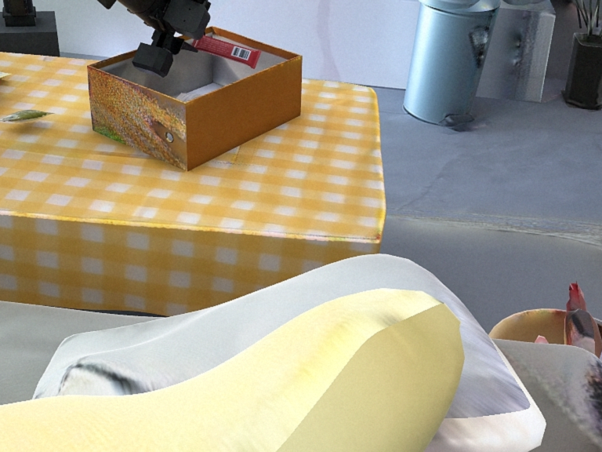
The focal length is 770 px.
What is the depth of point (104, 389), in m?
0.624
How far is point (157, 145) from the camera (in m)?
1.169
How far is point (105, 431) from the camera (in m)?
0.474
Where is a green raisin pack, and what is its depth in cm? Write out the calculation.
Position in the image: (29, 114)
Edge pixels: (0, 119), (50, 112)
Size in pixels = √((50 − 0)² + (119 − 112)²) = 50 px
Real size ≈ 7.6 cm
Depth = focal length × real size ÷ size in pixels = 770 × 7.6 ÷ 50 = 117.0 cm
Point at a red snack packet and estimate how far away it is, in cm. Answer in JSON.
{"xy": [242, 52], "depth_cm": 127.7}
